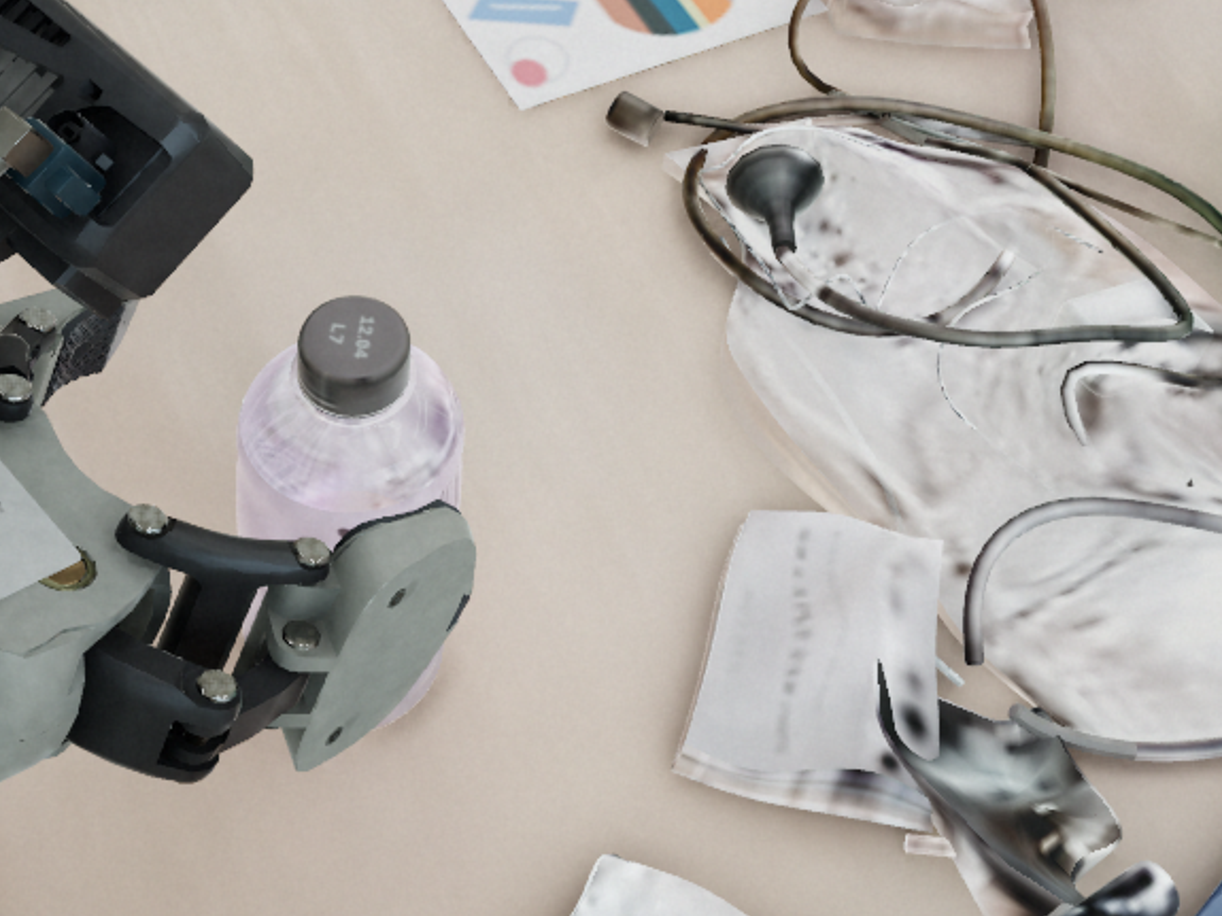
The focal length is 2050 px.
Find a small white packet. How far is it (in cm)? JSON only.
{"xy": [855, 594], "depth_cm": 68.6}
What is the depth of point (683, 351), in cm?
77.7
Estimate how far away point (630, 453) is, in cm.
74.3
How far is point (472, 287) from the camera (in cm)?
78.0
